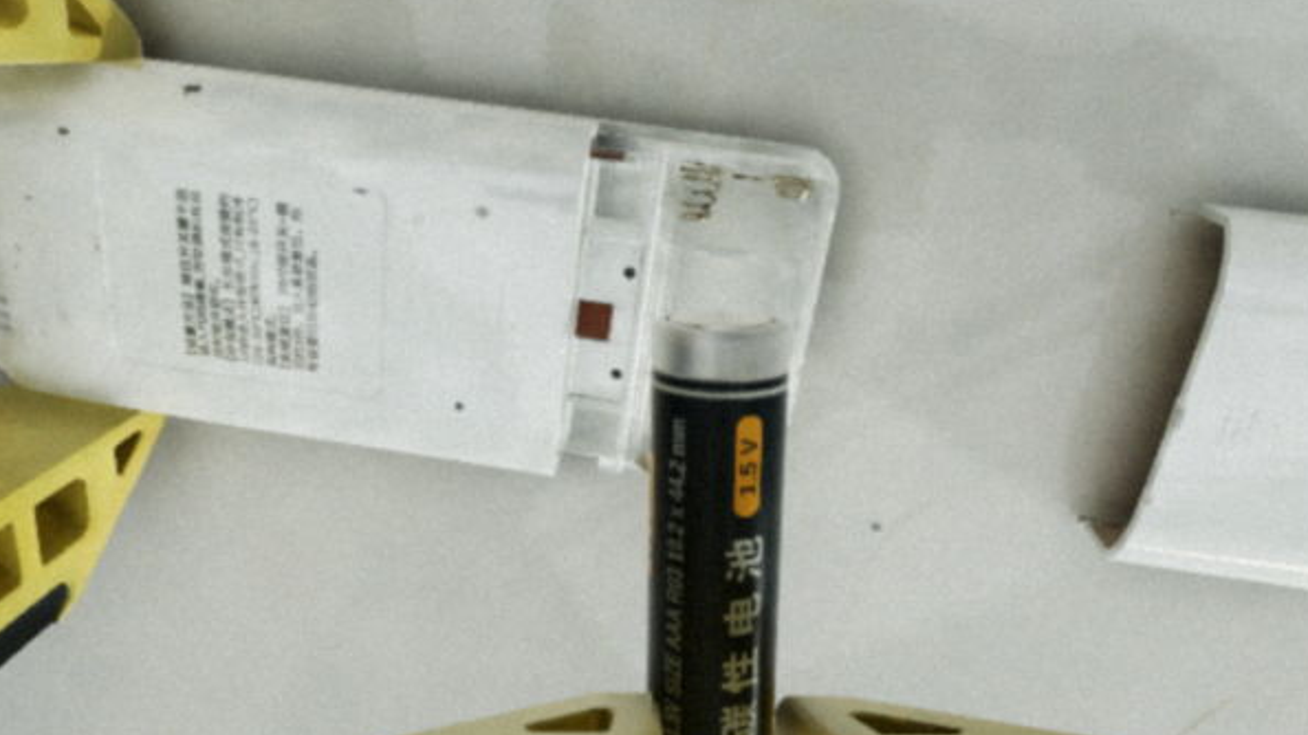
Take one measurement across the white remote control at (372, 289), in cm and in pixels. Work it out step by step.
Actual size ≈ 5.4 cm
Edge pixels: (352, 444), (399, 92)
Size in pixels = sqrt((399 - 352)^2 + (444 - 92)^2) = 355 px
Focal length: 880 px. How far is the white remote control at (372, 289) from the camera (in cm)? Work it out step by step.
Distance from the camera = focal length * actual size / size in pixels = 880 * 5.4 / 355 = 13.4 cm
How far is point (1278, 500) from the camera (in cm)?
12.4
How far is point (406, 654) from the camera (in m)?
0.176
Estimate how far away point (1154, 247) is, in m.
0.128
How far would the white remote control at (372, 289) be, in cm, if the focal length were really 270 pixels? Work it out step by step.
Distance from the camera = focal length * actual size / size in pixels = 270 * 5.4 / 355 = 4.1 cm
